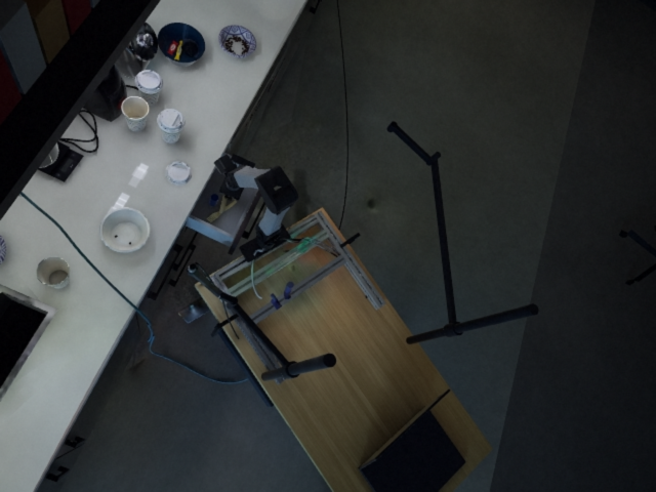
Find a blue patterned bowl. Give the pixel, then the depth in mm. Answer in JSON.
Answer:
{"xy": [242, 32], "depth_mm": 2042}

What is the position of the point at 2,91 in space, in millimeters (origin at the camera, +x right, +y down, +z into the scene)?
(-638, -302, 983)

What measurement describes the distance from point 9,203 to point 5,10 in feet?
1.198

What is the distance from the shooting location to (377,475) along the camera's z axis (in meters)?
1.813

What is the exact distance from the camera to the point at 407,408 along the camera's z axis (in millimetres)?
1945

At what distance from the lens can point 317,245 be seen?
78.47 inches

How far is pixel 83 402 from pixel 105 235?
0.520 meters

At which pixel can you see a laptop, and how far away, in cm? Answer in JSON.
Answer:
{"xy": [396, 465], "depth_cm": 184.4}

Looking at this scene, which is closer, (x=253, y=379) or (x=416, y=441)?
(x=416, y=441)

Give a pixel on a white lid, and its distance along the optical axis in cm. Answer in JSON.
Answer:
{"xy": [168, 122], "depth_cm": 172.1}

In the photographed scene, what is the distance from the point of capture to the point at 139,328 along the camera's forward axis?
2.068m

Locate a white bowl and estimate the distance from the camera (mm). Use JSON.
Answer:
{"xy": [117, 224], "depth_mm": 1687}

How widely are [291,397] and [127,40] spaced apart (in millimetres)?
1260

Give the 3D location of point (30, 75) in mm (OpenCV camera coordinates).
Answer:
(-623, -357, 1050)

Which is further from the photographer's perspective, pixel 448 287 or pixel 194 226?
pixel 194 226

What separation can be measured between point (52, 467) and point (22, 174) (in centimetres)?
101.2

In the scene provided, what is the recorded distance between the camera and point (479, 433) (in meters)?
2.007

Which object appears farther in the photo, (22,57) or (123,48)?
(123,48)

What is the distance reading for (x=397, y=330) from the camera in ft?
6.664

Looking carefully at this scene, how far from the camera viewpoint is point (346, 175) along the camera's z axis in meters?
3.062

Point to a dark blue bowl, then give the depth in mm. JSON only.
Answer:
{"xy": [171, 31], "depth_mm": 1921}

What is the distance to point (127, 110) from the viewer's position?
1.757 meters
